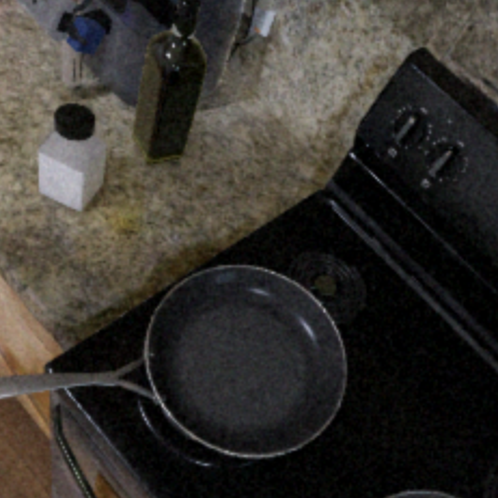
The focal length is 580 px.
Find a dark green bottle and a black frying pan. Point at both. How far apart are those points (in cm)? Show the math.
Dark green bottle: at (180, 57), depth ≈ 84.6 cm
Black frying pan: at (236, 395), depth ≈ 77.7 cm
Difference in the image plane ≈ 48.7 cm
Depth difference = 84.6 - 77.7 = 6.9 cm
Straight-line distance = sqrt(difference in the image plane^2 + depth difference^2) = sqrt(48.7^2 + 6.9^2) = 49.2 cm
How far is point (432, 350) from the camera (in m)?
0.947
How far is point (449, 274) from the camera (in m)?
0.980
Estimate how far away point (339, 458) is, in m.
0.796
